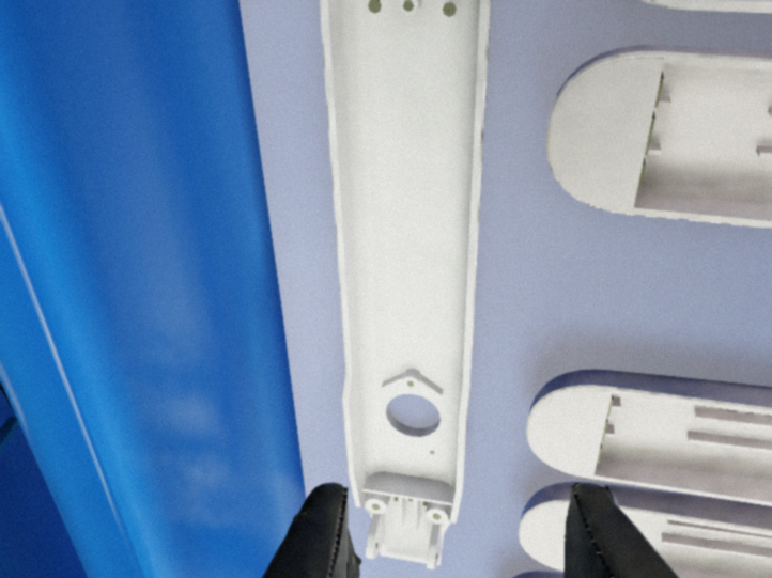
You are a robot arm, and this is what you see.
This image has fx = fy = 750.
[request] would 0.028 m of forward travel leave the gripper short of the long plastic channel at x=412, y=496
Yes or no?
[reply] Yes.
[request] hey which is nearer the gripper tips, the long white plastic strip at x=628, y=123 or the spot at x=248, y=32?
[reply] The long white plastic strip at x=628, y=123.
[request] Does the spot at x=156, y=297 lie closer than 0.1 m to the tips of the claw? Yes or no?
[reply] Yes.
